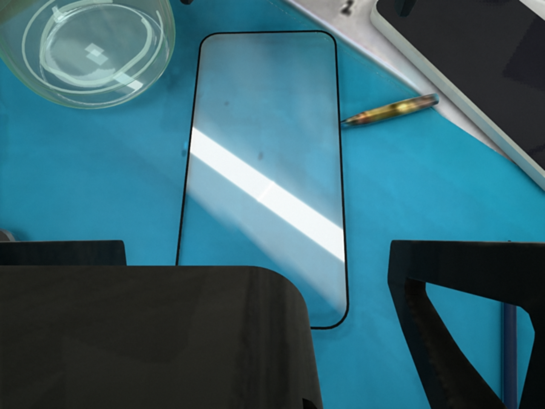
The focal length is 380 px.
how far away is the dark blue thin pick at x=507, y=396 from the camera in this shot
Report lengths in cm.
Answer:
14.2
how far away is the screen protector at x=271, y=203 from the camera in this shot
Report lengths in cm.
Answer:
16.7
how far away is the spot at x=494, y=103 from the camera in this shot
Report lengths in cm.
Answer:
18.1
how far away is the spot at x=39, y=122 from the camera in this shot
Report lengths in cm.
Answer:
18.5
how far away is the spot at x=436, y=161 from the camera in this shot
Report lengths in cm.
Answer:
18.0
